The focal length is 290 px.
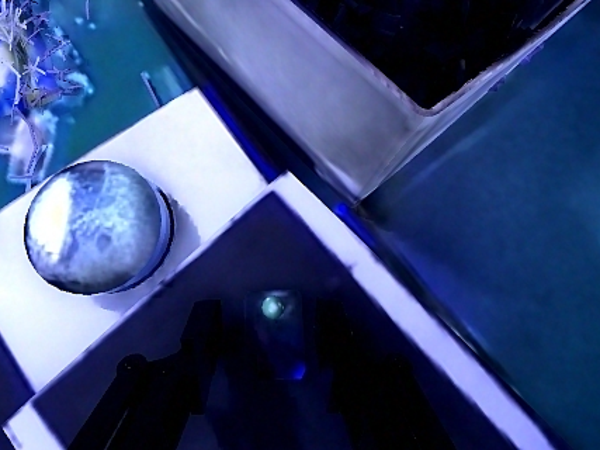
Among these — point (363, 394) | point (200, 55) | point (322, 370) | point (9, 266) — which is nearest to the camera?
point (363, 394)

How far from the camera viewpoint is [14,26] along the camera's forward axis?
12.8 cm

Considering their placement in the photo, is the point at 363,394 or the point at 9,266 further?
the point at 9,266

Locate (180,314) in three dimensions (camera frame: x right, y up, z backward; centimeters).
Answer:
(-4.8, -3.6, -11.3)

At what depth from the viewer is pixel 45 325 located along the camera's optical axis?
0.372 feet

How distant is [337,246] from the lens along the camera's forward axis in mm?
122

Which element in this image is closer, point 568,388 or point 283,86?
point 283,86

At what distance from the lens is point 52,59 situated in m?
0.138

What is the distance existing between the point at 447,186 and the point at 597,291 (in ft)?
0.258

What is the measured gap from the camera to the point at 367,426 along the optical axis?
6.8 centimetres

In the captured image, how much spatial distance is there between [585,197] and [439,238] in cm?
7.2

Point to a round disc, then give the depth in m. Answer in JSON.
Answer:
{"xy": [121, 214], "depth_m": 0.105}

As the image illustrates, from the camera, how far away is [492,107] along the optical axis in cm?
15.1

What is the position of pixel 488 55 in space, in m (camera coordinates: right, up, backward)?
(0.064, 0.058, -0.106)

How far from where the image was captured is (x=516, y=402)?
0.387 feet

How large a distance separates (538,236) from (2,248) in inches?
9.39

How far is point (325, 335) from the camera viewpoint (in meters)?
0.089

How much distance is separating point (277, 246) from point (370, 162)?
0.162 ft
